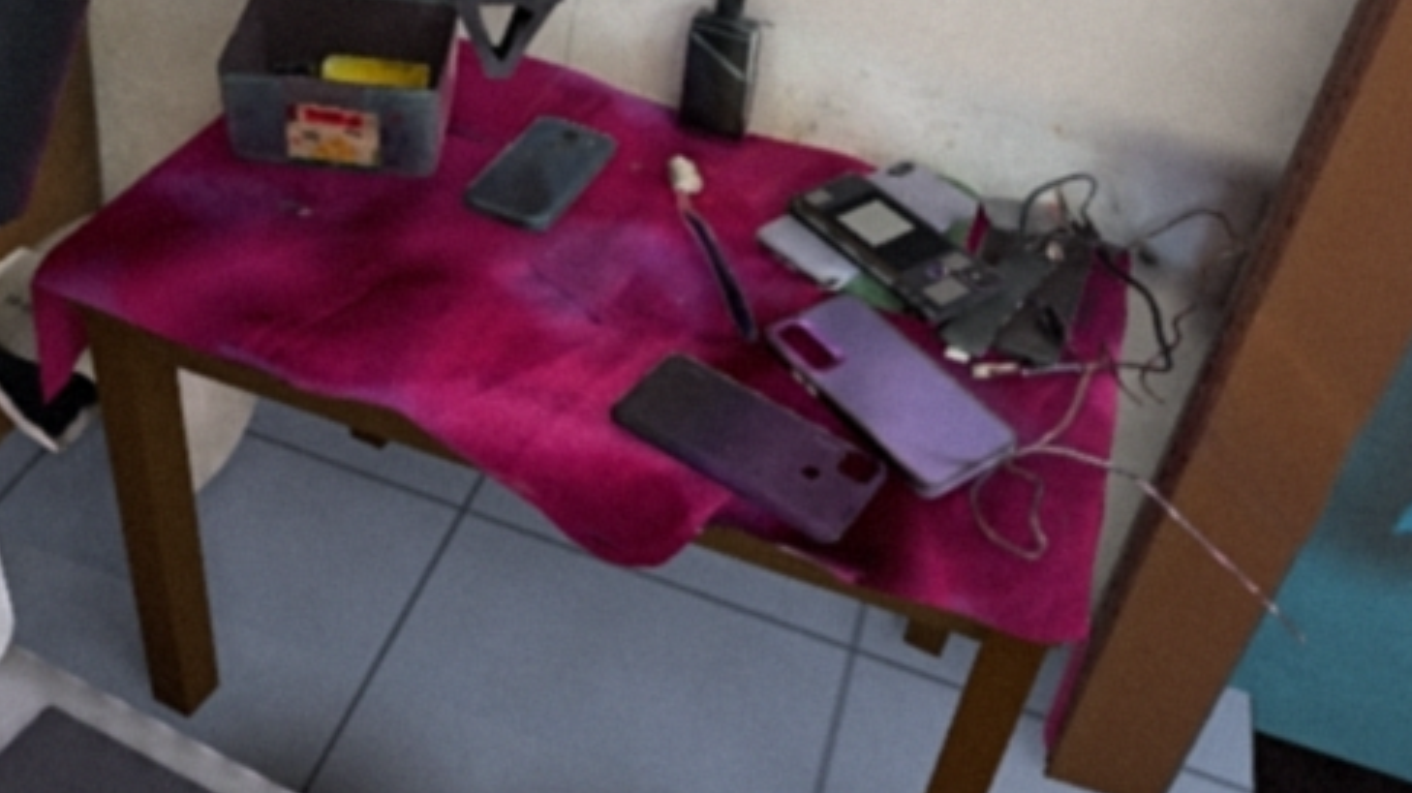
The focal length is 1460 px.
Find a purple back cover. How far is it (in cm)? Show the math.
Location: (692, 396)
Edge pixels: (636, 382), (861, 508)
Size in the image = √((861 − 636)² + (508 − 382)²) = 258 px
Real size ≈ 15.6 cm
Depth = focal length × real size / size in the image = 1460 × 15.6 / 258 = 88.3 cm
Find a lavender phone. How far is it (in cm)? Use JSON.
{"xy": [905, 416], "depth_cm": 88.7}
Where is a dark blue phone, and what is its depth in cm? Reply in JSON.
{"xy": [538, 196], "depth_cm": 100.7}
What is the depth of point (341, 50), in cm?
107.9
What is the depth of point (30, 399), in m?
1.281
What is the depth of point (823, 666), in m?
1.287
